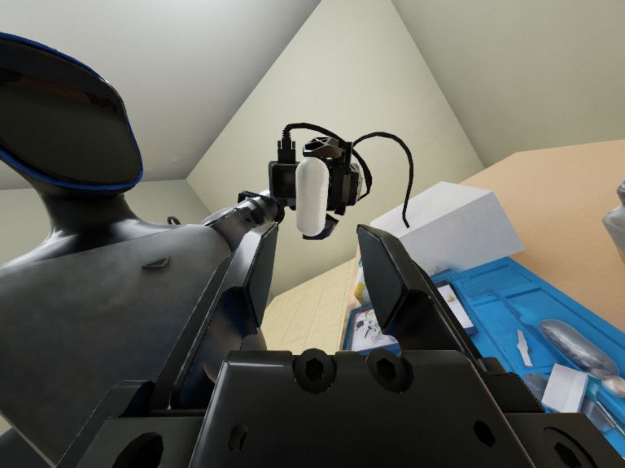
camera range to the metal block seen at <572, 392> (metres) ... 0.141
distance camera to the shiny grey capsule seen at <593, 368> (metres) ... 0.141
estimated depth of the white case shell seen at <309, 184> (metres) ... 0.124
pixel <197, 266> distance to camera (metres) ... 0.214
Euclidean the metal block seen at <572, 392>–the shiny grey capsule seen at <593, 368> (metres) ... 0.025
pixel <413, 324> distance from viewpoint (metres) ... 0.060
3D dist the white case shell seen at <309, 184> to pixel <16, 434> (metres) ... 0.885
